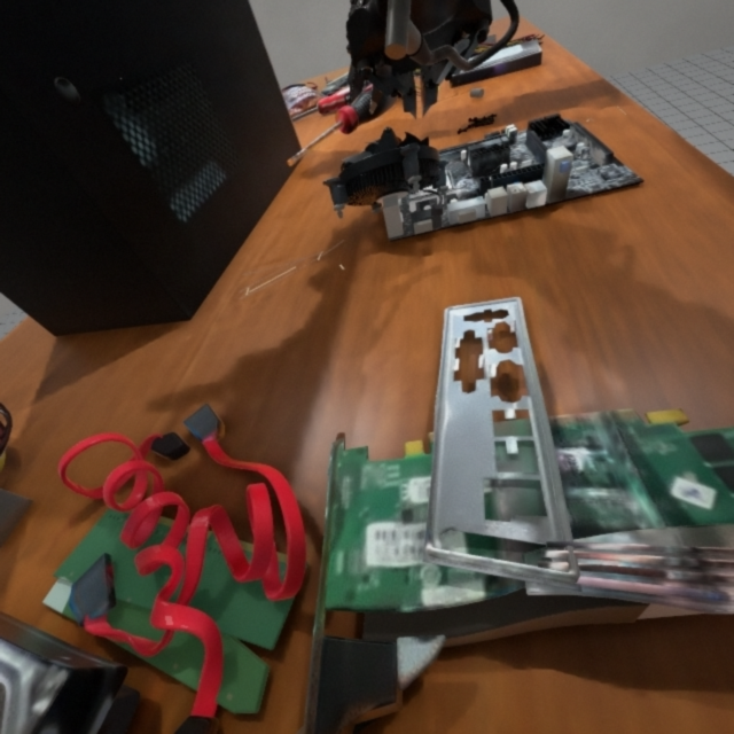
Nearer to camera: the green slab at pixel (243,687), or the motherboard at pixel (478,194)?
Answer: The green slab
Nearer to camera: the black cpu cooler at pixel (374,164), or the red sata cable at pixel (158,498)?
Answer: The red sata cable
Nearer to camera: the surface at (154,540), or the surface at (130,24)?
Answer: The surface at (154,540)
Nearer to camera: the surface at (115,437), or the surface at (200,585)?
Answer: The surface at (200,585)
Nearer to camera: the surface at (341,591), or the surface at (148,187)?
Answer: The surface at (341,591)
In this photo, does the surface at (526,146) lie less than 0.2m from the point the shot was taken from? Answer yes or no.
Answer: No
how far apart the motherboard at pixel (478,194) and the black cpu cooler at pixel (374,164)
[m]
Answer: Around 0.117m
